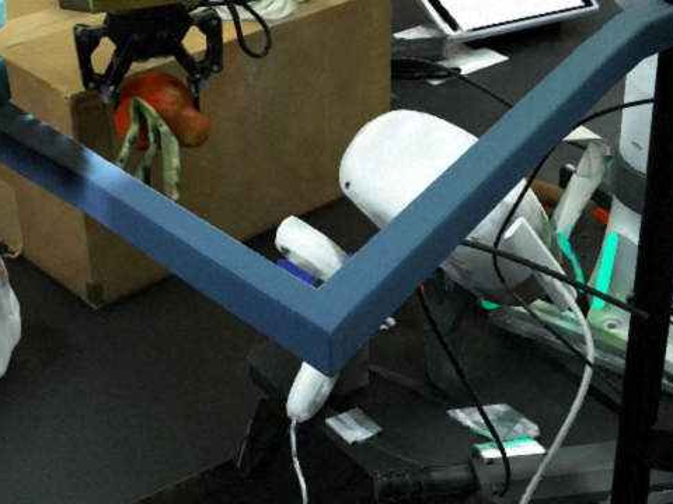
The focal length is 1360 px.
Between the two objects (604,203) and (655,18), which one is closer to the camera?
(655,18)

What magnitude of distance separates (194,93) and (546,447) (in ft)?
1.674

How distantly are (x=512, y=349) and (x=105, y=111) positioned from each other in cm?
51.3

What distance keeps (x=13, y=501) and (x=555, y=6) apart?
4.139 ft

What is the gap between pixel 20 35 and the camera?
152.1 centimetres

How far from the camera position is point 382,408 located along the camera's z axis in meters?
1.122

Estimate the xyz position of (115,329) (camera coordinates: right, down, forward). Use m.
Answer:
(-0.241, 0.085, 1.491)

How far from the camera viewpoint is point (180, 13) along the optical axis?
129.8 cm

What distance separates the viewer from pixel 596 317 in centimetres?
114.3

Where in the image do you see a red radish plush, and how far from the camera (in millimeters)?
(147,118), 1300 millimeters

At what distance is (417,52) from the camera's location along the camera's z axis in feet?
6.780

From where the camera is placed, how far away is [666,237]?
2.507 feet

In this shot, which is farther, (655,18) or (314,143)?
(314,143)

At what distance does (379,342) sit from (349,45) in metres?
0.547

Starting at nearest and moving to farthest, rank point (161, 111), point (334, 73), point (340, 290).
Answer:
1. point (340, 290)
2. point (161, 111)
3. point (334, 73)

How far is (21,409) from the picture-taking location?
4.505ft

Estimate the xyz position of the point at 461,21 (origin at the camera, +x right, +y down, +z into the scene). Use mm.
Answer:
(192, -353, 2089)

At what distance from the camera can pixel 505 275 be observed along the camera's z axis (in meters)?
1.013
